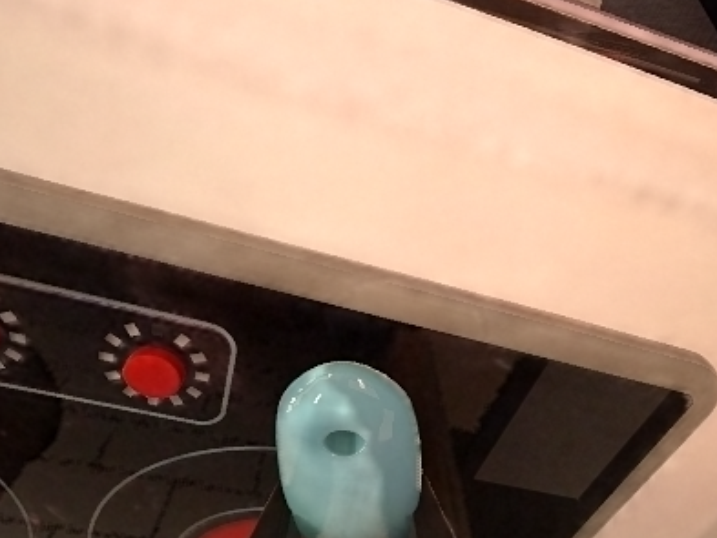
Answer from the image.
the slotted spatula at [334, 442]/the spot at pixel [88, 272] farther from lens = The spot at pixel [88, 272].
the spot at pixel [137, 124] camera distance = 0.07 m.
3D distance between the spot at pixel [677, 535] and the slotted spatula at [334, 442] = 0.14 m.
distance the spot at pixel [10, 475] to the spot at pixel [537, 440] = 0.13 m.
viewer distance to the spot at pixel [35, 343] = 0.09 m.
